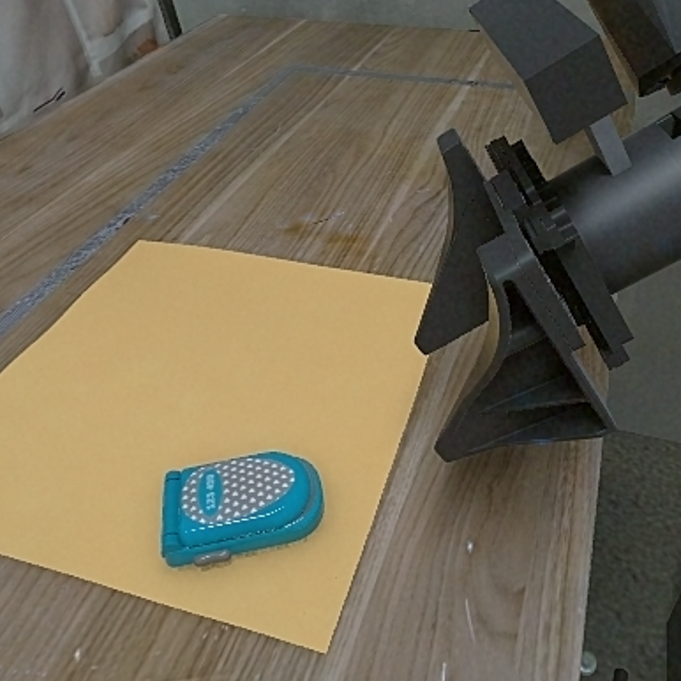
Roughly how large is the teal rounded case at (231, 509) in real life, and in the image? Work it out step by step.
Physical span ≈ 8.9 cm
Opposite edges: (162, 523), (322, 491)
Apparent span = √((322 − 162)² + (523 − 491)²) = 163 px
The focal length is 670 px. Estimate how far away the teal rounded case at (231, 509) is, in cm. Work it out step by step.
Distance = focal length × physical span ÷ apparent span = 670 × 8.9 ÷ 163 = 36.6 cm
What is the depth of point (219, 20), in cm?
118.2
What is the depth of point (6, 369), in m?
0.494
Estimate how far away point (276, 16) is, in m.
1.190
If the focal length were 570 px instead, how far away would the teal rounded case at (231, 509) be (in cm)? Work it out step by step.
Distance = focal length × physical span ÷ apparent span = 570 × 8.9 ÷ 163 = 31.1 cm
